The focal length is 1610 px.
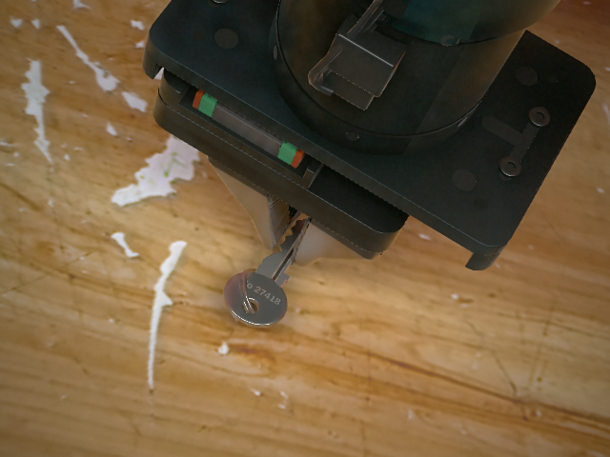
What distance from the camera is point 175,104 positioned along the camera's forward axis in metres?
0.400

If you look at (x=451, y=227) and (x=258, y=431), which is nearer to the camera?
(x=451, y=227)

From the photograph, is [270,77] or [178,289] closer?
[270,77]

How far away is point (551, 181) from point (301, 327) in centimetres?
10.7

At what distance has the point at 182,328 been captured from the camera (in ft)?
1.592

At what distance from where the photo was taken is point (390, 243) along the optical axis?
0.406 metres

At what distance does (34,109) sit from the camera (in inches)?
19.98

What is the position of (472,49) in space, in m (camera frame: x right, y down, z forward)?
(0.037, -0.039, 0.352)

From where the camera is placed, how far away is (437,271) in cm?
51.6

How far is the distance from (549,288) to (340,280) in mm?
71

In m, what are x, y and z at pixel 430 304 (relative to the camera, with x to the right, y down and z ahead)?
(0.040, 0.024, 0.510)

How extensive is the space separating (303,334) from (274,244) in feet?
0.106

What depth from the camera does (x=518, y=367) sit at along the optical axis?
0.507 m

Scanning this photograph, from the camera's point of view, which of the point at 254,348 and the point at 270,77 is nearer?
the point at 270,77

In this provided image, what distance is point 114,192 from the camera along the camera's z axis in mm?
501

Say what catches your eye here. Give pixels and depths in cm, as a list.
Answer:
- key (253,289): 47.4 cm

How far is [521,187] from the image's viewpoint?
15.52 inches

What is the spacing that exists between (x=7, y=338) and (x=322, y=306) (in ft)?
0.320
